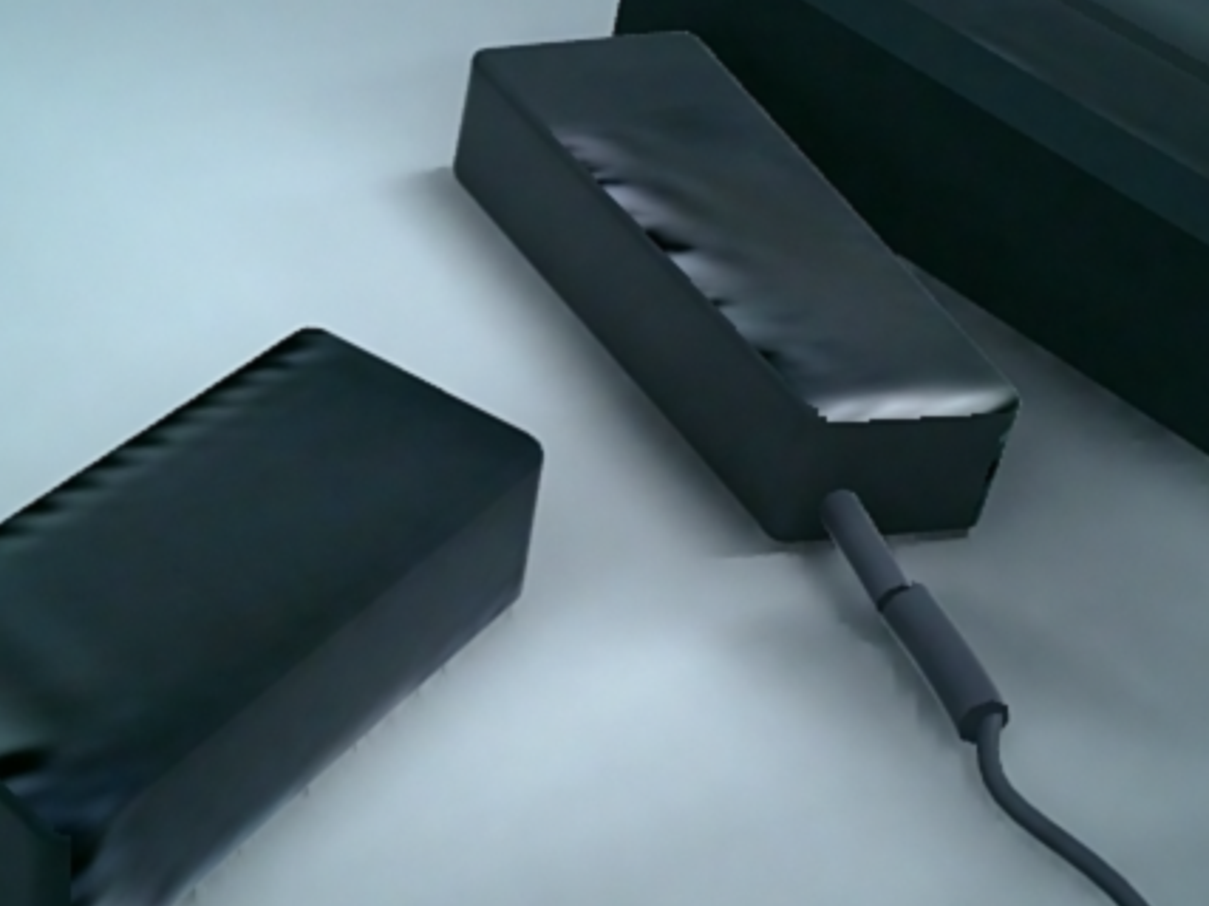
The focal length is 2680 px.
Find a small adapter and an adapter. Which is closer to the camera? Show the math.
Small adapter: pixel (284, 502), depth ~ 37.3 cm
Adapter: pixel (777, 253), depth ~ 46.2 cm
Compare the depths: 37.3 < 46.2
Closer: small adapter
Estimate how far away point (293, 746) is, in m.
0.359
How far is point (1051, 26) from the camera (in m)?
0.520
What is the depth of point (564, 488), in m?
0.442
